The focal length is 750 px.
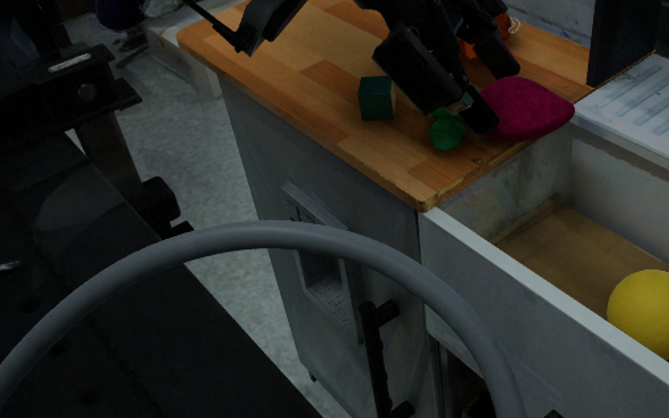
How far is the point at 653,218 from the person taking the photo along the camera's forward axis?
589mm

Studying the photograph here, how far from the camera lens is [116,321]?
0.271 meters

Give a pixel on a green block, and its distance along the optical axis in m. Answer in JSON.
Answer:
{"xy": [382, 106], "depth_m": 0.615}

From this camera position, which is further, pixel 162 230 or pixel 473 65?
pixel 473 65

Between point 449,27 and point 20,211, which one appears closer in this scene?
point 20,211

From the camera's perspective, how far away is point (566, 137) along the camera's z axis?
621mm

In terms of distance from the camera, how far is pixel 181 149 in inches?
65.67

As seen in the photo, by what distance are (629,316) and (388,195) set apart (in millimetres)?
201

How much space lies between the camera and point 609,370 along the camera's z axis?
45.2 centimetres

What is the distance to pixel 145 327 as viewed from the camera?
0.874ft

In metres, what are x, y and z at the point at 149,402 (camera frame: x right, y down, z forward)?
(-0.055, 0.058, 0.231)

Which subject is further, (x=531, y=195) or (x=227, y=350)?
(x=531, y=195)

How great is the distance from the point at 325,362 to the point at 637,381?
0.588 meters

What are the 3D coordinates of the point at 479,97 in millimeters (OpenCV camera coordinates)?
(105, -80, 535)

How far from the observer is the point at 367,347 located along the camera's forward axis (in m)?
0.693

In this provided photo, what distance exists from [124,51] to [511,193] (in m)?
1.667

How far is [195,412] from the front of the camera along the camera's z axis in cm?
23.6

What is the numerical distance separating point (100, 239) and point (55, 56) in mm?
1531
